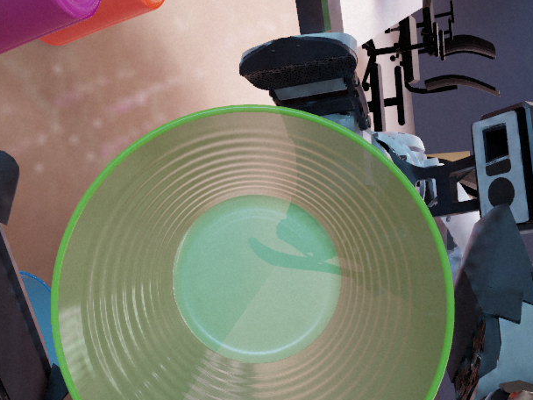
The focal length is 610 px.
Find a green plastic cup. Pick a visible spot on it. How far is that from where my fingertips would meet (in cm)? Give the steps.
Where the fingertips would meet: at (246, 215), depth ≈ 13.4 cm
Green plastic cup: at (280, 282), depth ≈ 19.6 cm
Forward = object depth - fingertip depth = 19.6 - 13.4 = 6.2 cm
Right of the fingertips ≈ 1.2 cm
Down from the fingertips ≈ 2.2 cm
Distance = √(forward² + right² + down²) = √(6.2² + 1.2² + 2.2²) = 6.7 cm
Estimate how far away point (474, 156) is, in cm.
34.7
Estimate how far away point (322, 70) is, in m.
0.319
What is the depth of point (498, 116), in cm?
33.1
